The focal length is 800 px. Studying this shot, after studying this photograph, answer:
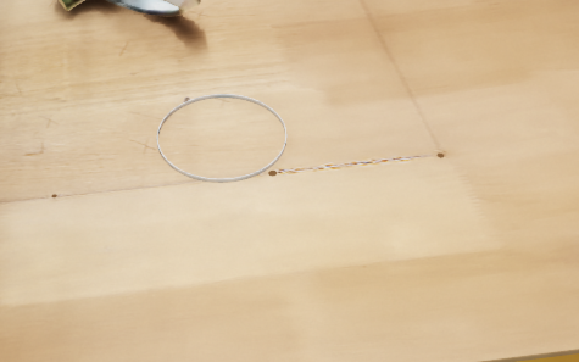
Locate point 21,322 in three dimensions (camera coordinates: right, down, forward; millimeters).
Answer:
(-134, 71, 391)

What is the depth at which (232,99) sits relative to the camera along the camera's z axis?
524 mm

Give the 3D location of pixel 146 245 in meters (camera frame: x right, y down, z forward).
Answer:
(-0.078, 0.035, 0.431)

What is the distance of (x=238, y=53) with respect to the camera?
0.561m

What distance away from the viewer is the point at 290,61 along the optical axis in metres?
0.555

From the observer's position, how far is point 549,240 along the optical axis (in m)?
0.445

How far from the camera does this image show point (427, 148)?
496mm

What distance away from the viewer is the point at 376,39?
1.892ft

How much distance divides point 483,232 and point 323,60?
0.578ft

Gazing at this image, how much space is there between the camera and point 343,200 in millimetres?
462

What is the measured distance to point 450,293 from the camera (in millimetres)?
416

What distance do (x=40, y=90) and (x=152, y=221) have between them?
0.474 ft

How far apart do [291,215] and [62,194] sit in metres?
0.133

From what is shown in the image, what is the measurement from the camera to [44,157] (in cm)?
47.8

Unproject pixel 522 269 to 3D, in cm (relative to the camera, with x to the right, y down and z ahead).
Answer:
(12.1, 4.7, 43.0)

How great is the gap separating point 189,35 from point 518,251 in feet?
0.901
